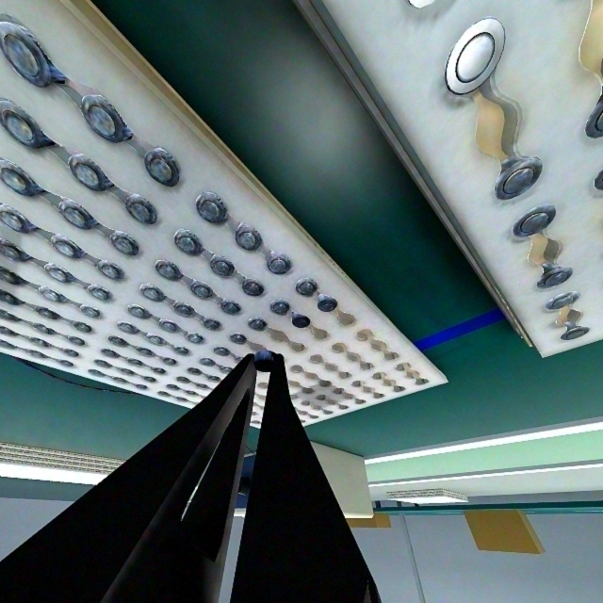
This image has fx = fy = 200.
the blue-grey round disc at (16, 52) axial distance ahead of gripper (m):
0.017
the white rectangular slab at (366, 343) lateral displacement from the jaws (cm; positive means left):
-6.6
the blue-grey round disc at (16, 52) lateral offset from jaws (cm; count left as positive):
6.3
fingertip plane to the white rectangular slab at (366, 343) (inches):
1.6
